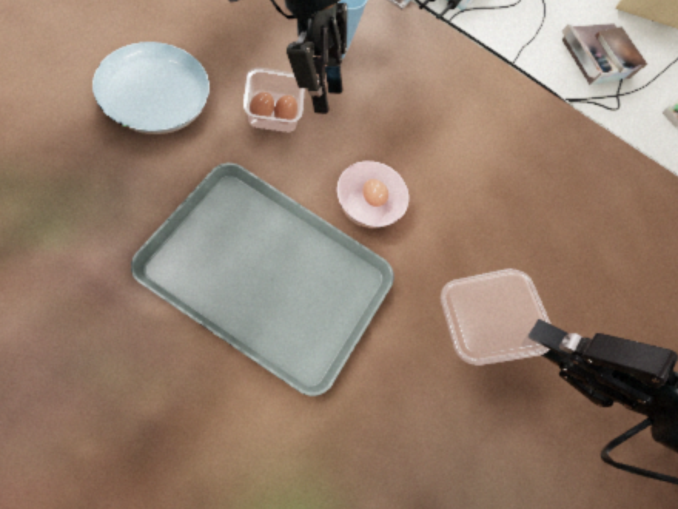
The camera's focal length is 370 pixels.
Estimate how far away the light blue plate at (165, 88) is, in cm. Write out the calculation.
Physical size: about 18.1 cm
Edges: (101, 62), (200, 111)
Apparent size = sqrt((200 - 101)^2 + (111 - 62)^2) = 110 px
Distance from the camera = focal length * physical size / apparent size = 370 * 18.1 / 110 = 60.9 cm
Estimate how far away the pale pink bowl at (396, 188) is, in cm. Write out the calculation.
Physical size: about 11.7 cm
Edges: (337, 195), (407, 195)
Apparent size = 407 - 337 = 70 px
Distance from the camera = focal length * physical size / apparent size = 370 * 11.7 / 70 = 61.8 cm
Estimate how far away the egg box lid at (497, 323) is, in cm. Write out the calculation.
Physical size: about 10.2 cm
Edges: (487, 273), (505, 360)
Apparent size = sqrt((505 - 487)^2 + (360 - 273)^2) = 89 px
Distance from the camera = focal length * physical size / apparent size = 370 * 10.2 / 89 = 42.4 cm
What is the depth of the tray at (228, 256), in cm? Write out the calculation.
Physical size: about 34.9 cm
Edges: (174, 211), (360, 338)
Apparent size = sqrt((360 - 174)^2 + (338 - 211)^2) = 225 px
Distance from the camera = focal length * physical size / apparent size = 370 * 34.9 / 225 = 57.4 cm
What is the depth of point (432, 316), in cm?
59.4
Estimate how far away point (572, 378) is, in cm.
38.8
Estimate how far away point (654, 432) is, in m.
0.34
